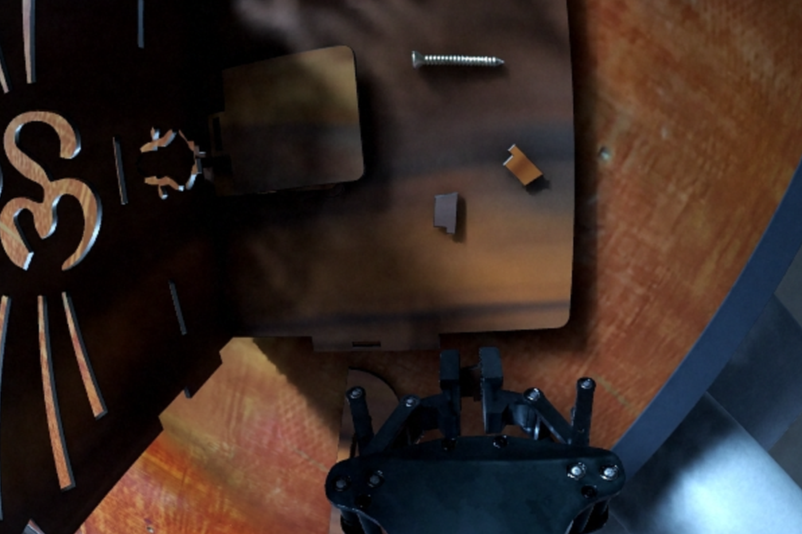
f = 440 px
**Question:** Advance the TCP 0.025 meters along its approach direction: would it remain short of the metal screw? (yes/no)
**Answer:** yes

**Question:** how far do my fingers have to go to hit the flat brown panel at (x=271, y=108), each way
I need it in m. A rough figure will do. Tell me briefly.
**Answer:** Approximately 0.08 meters left, 0.10 meters up and 0.04 meters forward.

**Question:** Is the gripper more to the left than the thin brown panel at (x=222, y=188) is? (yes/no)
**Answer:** no

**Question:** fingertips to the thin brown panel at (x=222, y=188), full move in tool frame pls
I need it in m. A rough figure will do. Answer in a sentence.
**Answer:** Measured from the fingertips in the gripper frame, the thin brown panel at (x=222, y=188) lies 0.11 meters left, 0.07 meters up and 0.03 meters forward.

